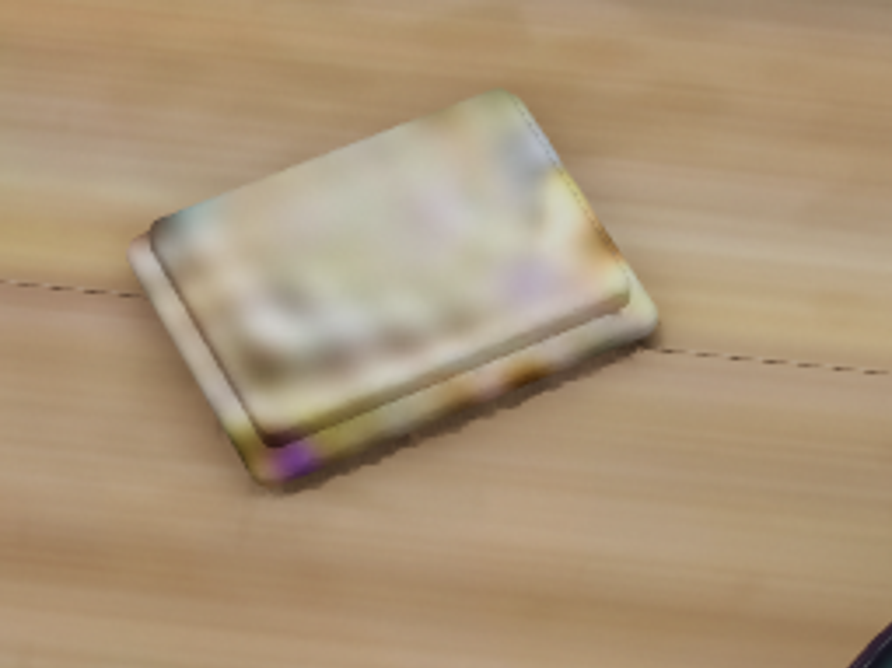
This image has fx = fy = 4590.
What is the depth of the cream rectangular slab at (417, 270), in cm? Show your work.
Real span ≈ 10.5 cm
Endpoints: (185, 365), (587, 201)
Span in pixels = √((587 - 185)² + (365 - 201)²) = 434 px
Depth = focal length · real span / span in pixels = 4590 · 10.5 / 434 = 111.0 cm
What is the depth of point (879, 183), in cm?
114.9
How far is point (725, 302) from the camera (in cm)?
112.7
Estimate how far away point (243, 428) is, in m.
1.087
